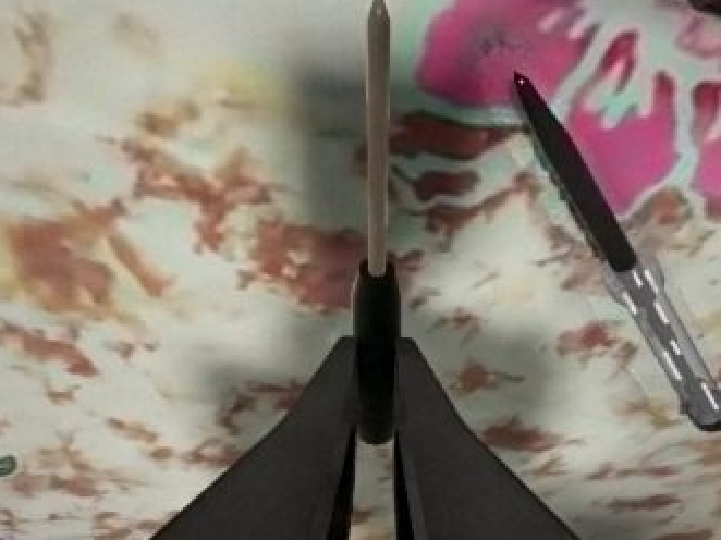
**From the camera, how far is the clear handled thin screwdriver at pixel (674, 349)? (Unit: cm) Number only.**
15.9

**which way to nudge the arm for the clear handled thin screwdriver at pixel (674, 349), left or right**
right

